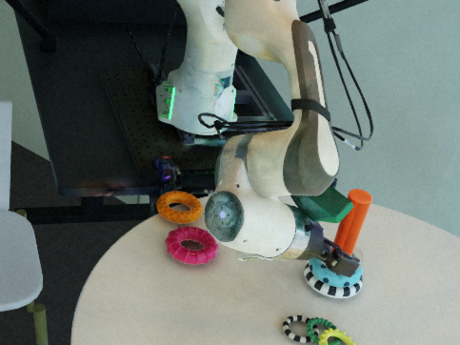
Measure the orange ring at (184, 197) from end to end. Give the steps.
True size ≈ 8.6 cm
Opposite edges: (157, 202), (201, 211)
Apparent size = √((201 − 157)² + (211 − 202)²) = 45 px
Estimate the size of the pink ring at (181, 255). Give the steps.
True size ≈ 9.7 cm
Opposite edges: (164, 240), (217, 250)
Apparent size = √((217 − 164)² + (250 − 240)²) = 54 px
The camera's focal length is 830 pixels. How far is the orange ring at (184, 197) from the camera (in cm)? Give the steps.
Distance from the camera = focal length × true size / apparent size = 830 × 8.6 / 45 = 158.6 cm
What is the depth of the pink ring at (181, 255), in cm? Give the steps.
Distance from the camera = focal length × true size / apparent size = 830 × 9.7 / 54 = 149.1 cm
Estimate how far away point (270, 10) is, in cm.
121.7
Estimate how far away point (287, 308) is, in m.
1.43
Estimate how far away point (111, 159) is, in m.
1.79
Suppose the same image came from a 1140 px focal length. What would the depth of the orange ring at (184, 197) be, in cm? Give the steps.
Distance from the camera = focal length × true size / apparent size = 1140 × 8.6 / 45 = 217.9 cm
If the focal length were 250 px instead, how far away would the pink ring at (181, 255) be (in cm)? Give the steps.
Distance from the camera = focal length × true size / apparent size = 250 × 9.7 / 54 = 44.9 cm
